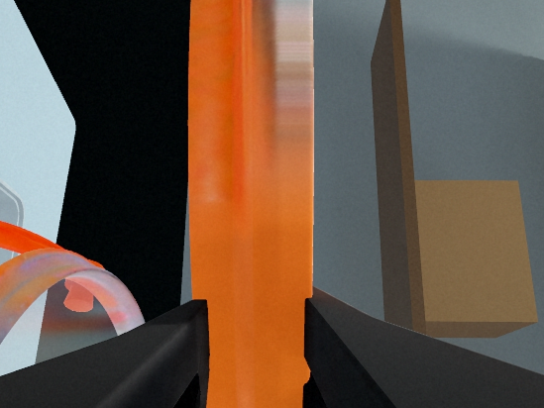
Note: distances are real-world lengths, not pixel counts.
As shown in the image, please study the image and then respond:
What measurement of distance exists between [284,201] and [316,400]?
32mm

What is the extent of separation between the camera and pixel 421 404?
40mm

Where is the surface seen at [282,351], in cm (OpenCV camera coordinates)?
(0.2, 2.3, 9.2)

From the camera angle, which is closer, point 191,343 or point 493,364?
point 493,364

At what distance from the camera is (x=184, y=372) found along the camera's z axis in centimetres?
8.3

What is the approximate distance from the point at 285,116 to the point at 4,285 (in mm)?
92

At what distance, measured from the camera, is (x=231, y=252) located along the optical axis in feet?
0.34

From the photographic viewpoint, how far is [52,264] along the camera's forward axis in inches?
6.57

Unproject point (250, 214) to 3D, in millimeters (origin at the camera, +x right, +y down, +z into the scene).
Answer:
(-3, 2, 92)

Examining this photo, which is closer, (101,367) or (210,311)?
(101,367)

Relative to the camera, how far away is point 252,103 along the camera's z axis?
90mm

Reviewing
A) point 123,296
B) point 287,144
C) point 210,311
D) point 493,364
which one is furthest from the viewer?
point 123,296

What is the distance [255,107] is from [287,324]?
0.109 feet

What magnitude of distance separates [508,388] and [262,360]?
2.24 inches

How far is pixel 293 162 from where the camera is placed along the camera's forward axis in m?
0.09

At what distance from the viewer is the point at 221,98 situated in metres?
0.10

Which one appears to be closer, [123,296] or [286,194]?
[286,194]

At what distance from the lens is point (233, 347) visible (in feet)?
0.36

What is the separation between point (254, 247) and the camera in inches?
3.60

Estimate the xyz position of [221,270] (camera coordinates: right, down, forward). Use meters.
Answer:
(-0.009, 0.012, 0.106)

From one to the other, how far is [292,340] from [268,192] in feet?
0.08

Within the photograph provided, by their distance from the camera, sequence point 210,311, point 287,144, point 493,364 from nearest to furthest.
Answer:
1. point 493,364
2. point 287,144
3. point 210,311
